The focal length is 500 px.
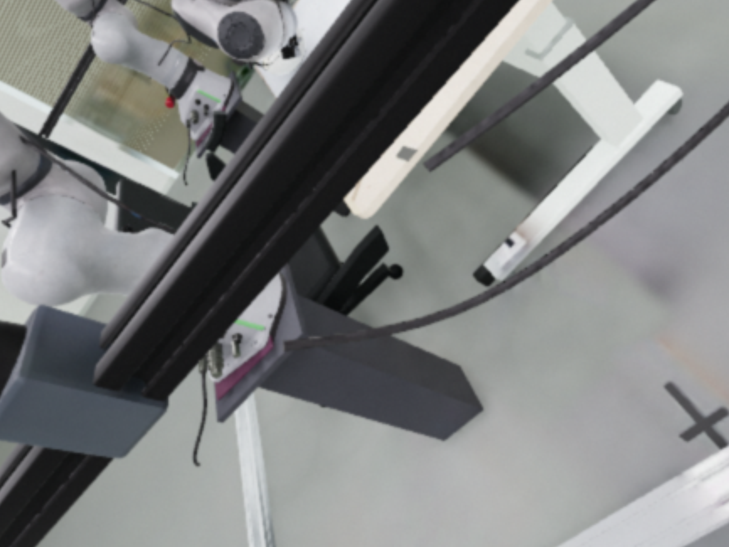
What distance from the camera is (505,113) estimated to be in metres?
0.227

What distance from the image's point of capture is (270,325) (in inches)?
32.73

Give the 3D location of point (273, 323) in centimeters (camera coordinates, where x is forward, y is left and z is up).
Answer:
(83.1, 15.0, -8.2)

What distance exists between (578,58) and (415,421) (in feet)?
3.340

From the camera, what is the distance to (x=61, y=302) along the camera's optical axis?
24.57 inches

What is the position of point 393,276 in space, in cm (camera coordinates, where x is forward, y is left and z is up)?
(156.1, -8.7, -0.9)

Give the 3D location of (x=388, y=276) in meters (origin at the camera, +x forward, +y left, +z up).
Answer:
(1.554, -0.071, -0.009)

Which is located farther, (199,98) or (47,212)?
(199,98)

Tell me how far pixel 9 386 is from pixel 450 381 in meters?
1.034

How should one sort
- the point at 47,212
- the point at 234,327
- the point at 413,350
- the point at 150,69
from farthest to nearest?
1. the point at 150,69
2. the point at 413,350
3. the point at 234,327
4. the point at 47,212

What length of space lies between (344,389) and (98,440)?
0.736 metres

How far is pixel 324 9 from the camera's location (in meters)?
1.262

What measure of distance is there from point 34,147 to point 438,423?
0.959m

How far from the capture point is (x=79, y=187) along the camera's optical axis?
2.230 ft

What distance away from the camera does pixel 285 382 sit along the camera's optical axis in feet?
3.040

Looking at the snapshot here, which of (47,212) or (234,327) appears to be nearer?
(47,212)

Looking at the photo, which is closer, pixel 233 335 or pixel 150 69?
pixel 233 335

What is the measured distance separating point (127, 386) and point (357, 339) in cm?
12.6

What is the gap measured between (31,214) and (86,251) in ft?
0.275

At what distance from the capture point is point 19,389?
0.236 meters

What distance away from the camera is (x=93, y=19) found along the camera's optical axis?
1.274 m

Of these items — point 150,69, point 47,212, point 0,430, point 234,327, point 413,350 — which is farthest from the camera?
point 150,69

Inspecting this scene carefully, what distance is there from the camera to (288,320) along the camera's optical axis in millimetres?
821
